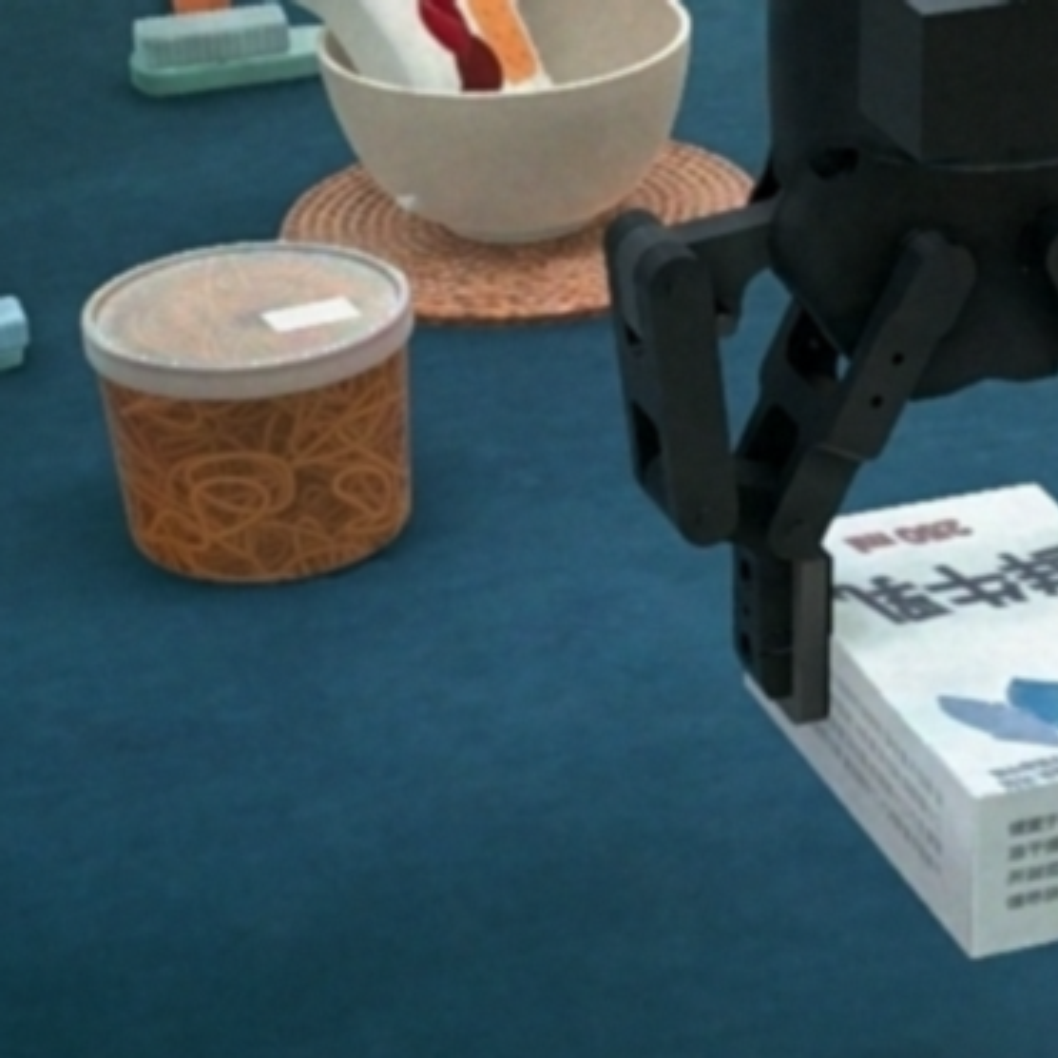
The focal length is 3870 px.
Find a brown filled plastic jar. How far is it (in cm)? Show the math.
Location: (295, 471)
Endpoints: (119, 483), (409, 453)
Size in pixels = √((409 − 119)² + (483 − 453)²) = 292 px
Actual size ≈ 7.9 cm
Distance from the camera = focal length × actual size / size in pixels = 3870 × 7.9 / 292 = 104.7 cm
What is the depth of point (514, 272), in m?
1.230
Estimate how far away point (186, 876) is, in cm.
92.2
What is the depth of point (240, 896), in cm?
91.3
